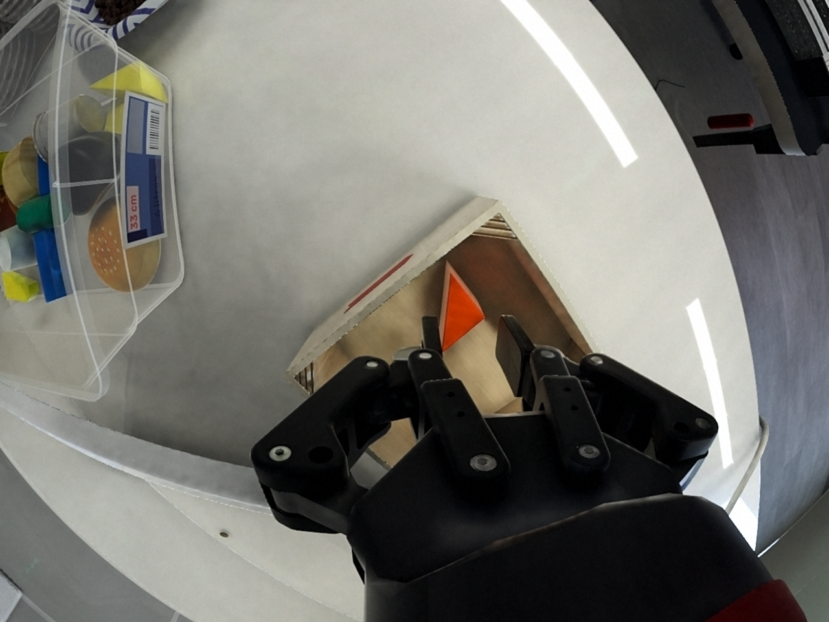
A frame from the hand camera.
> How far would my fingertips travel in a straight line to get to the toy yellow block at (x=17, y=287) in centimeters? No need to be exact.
43
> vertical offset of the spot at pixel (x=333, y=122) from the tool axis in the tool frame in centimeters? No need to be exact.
up 11
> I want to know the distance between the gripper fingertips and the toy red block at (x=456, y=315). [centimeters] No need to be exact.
2
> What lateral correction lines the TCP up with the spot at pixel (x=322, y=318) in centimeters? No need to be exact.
left 8
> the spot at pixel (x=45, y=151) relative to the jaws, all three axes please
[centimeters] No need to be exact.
left 29; up 13; forward 3
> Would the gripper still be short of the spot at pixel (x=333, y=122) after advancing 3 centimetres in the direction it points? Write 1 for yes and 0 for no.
1
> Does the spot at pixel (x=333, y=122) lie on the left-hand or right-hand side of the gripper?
left
